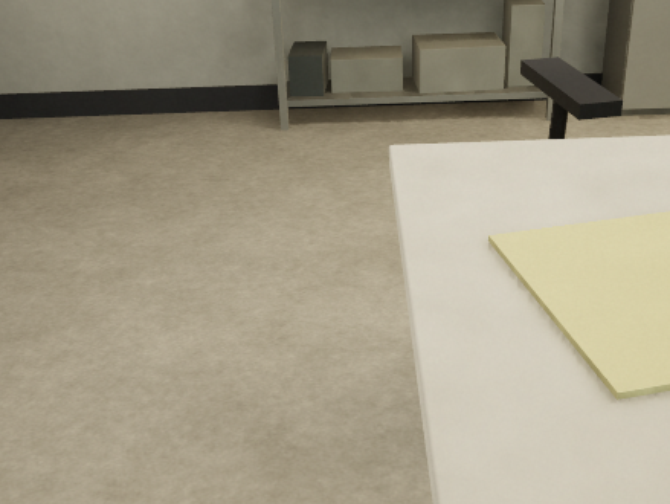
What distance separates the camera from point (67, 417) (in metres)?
1.867

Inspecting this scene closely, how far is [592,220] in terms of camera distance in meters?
0.950

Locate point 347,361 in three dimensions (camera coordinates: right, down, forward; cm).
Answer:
(2.8, 24.6, 200.7)

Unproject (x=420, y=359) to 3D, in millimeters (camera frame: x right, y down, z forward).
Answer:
(70, 89, 733)

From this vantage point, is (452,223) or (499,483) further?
(452,223)

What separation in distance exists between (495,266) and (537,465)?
0.950 feet

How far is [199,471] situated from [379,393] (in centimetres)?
41.9

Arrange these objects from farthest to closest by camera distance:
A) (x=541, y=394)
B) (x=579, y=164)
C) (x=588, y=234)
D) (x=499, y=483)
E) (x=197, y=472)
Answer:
(x=197, y=472) → (x=579, y=164) → (x=588, y=234) → (x=541, y=394) → (x=499, y=483)

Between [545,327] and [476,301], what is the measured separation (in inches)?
2.81

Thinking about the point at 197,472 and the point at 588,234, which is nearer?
the point at 588,234

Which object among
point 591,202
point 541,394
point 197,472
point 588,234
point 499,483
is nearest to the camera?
point 499,483

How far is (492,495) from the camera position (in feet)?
1.926

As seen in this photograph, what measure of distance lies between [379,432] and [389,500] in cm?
19.2

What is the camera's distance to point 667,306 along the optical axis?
776 mm

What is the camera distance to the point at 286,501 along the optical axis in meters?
1.615

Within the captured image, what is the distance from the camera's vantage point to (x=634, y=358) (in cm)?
70.8

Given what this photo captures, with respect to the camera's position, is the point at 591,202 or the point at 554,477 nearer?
the point at 554,477

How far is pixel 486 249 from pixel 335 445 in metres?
0.943

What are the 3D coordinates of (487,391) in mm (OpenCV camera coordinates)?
(118, 108, 689)

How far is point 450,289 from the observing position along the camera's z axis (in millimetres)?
832

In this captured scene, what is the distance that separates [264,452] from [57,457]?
0.407 m

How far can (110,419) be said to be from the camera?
6.090 ft

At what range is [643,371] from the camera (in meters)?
0.691
